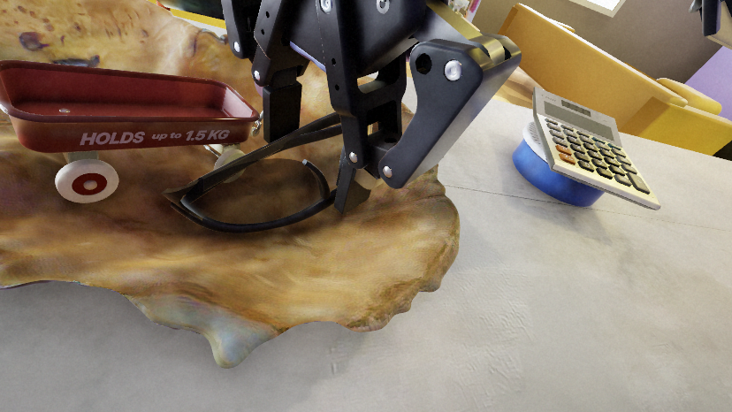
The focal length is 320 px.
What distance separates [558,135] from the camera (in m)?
0.31

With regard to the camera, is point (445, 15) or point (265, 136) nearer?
point (445, 15)

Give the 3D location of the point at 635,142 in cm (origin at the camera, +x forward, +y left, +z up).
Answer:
(53.8, -44.4, 10.6)

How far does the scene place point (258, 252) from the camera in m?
0.16

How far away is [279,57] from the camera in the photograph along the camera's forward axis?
14.7 cm

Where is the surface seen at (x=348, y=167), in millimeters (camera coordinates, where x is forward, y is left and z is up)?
(146, 8, 18)

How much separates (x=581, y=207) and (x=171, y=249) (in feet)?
1.16

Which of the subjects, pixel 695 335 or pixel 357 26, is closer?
pixel 357 26

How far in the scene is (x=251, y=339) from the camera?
3.98 inches

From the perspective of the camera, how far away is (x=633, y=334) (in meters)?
0.22

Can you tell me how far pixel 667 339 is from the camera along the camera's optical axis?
0.23 m

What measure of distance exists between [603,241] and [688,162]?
434 mm

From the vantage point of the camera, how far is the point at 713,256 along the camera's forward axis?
339mm

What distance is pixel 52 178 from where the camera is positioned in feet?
0.47

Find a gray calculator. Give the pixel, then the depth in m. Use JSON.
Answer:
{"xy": [596, 137], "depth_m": 0.335}

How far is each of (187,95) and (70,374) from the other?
143 millimetres

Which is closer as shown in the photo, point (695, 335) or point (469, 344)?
point (469, 344)

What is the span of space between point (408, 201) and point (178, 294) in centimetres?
11.8
